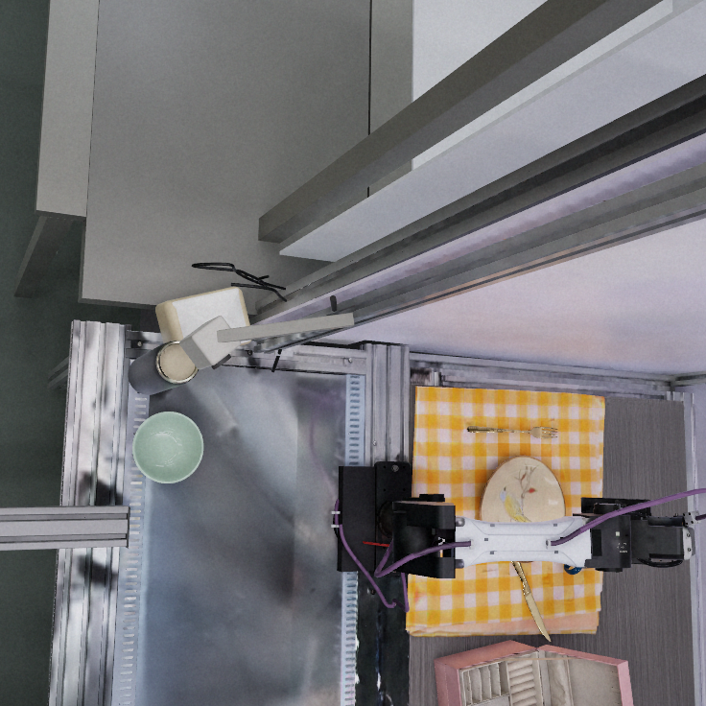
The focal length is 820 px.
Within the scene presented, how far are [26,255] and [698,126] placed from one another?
1409 millimetres

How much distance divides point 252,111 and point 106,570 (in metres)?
0.803

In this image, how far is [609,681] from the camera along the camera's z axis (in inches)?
54.69

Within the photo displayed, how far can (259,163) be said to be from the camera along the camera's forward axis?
1.430m

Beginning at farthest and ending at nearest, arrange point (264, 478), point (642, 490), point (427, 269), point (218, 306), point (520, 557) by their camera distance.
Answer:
point (642, 490) → point (264, 478) → point (218, 306) → point (520, 557) → point (427, 269)

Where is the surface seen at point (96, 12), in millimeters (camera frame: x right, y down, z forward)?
(-417, -553, 1332)

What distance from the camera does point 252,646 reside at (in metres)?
1.335

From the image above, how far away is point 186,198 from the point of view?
136.4cm

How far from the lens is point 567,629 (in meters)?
1.613

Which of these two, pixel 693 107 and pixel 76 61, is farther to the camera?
pixel 76 61

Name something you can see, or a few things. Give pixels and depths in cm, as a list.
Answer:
- green bowl (155, 457): 129.5 cm
- pink jewelry box (570, 675): 145.3 cm
- dark flask (152, 380): 116.5 cm

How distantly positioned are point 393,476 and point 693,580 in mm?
799

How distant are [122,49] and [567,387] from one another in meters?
1.063

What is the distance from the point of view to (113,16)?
1343 mm

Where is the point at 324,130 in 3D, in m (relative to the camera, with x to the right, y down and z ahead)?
(-0.052, -0.405, 1.494)

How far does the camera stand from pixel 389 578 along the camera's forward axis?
145.7 centimetres

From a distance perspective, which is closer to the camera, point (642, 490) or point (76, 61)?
point (76, 61)

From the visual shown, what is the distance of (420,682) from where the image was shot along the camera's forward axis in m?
1.461
